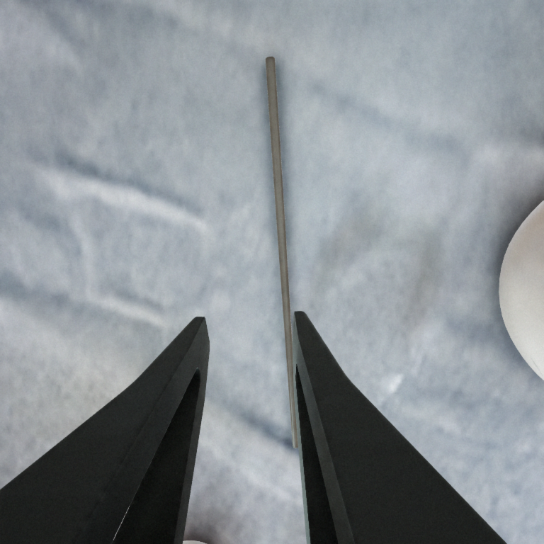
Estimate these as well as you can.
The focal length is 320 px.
Q: Can you tell how far the chopstick at pixel (x=277, y=183) is from the camera?
1) 0.095 m
2) 0.193 m
A: 2) 0.193 m
Q: Depth to the spot at (x=432, y=415), please.
1) 0.215 m
2) 0.129 m
A: 1) 0.215 m
Q: Say the depth of the spot at (x=219, y=305).
1) 0.417 m
2) 0.210 m
A: 2) 0.210 m
Q: What distance separates the spot at (x=432, y=415) from the chopstick at pixel (x=277, y=183)?
1) 0.059 m
2) 0.185 m
3) 0.328 m
4) 0.105 m
A: 2) 0.185 m
Q: Please tell me the depth of the spot at (x=316, y=316) as seen from the camera.
1) 0.107 m
2) 0.209 m
A: 2) 0.209 m
Q: Find the depth of the spot at (x=276, y=278).
1) 0.045 m
2) 0.207 m
3) 0.097 m
4) 0.021 m
A: 2) 0.207 m
Q: Say how far the spot at (x=421, y=273) is from the spot at (x=519, y=97).
1) 0.390 m
2) 0.118 m
3) 0.214 m
A: 2) 0.118 m
